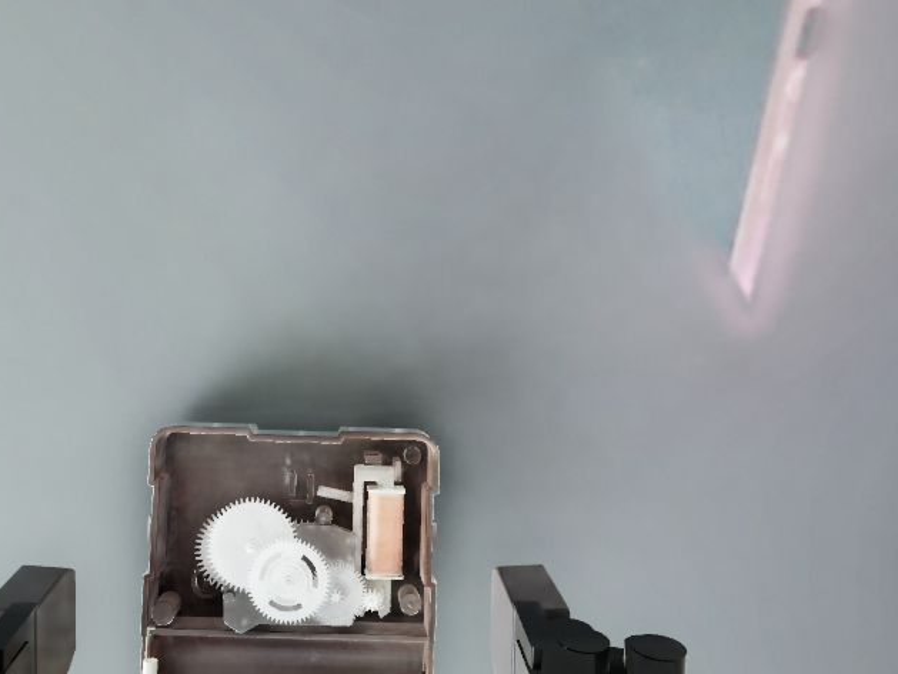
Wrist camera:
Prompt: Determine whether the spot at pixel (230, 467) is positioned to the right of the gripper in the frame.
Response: Nope.

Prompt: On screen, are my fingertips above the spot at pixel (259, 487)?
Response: Nope.

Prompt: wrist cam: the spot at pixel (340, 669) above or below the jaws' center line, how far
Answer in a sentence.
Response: It's 2.3 centimeters down.

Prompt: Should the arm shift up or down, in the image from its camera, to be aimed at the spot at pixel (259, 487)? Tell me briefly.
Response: Up, in its own frame.

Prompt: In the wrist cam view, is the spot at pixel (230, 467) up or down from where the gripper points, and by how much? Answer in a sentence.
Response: Jog 1.5 centimeters up.

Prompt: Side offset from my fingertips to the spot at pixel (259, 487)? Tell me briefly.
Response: About 0.7 centimeters to the left.

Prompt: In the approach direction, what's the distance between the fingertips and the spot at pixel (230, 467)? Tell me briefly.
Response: Estimated 2.9 centimeters.

